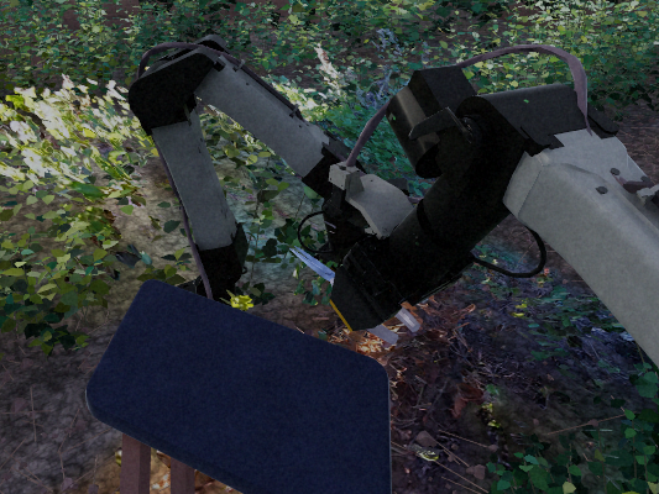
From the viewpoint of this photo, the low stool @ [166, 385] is 54.4 cm away.
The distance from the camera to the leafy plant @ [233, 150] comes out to 101.4 cm.
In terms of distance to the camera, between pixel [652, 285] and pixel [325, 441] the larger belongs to pixel [325, 441].
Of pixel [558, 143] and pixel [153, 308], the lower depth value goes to pixel [558, 143].
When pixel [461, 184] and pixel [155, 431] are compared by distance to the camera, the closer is pixel [461, 184].
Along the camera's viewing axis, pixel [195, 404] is 52.6 cm out.
